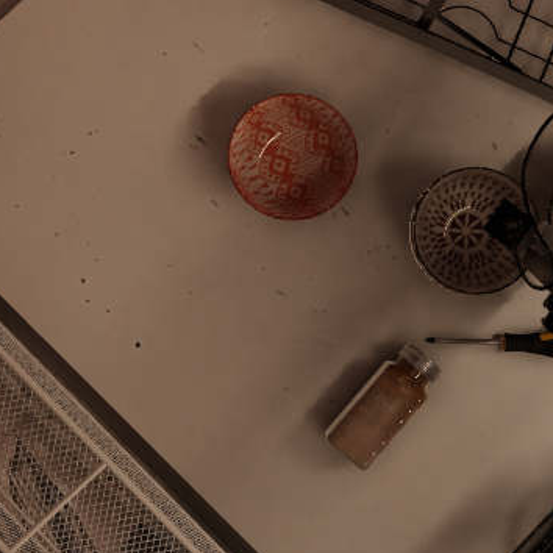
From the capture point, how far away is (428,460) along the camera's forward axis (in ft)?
3.262

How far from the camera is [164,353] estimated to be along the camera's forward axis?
99.8cm

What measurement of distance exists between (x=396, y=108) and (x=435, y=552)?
16.67 inches

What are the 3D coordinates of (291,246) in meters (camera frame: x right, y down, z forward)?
(0.015, -0.029, 0.997)

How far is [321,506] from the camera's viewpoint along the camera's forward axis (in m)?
0.995

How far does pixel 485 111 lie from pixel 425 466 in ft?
1.132

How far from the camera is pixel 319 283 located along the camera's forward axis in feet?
3.269

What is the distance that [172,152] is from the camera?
99.8cm

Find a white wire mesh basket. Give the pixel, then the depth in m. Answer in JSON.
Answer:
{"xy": [114, 467], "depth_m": 0.635}

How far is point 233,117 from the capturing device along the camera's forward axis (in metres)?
0.998

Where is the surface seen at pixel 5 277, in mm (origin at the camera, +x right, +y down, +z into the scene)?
(-249, 0, 1000)

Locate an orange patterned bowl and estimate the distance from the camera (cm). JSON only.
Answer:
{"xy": [297, 171], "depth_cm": 98.8}

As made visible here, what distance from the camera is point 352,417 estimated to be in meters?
0.948

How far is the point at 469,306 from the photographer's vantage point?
3.263 feet

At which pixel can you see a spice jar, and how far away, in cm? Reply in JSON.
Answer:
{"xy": [397, 378], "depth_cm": 94.7}

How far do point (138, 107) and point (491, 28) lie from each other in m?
0.349

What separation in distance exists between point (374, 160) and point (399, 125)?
0.041m
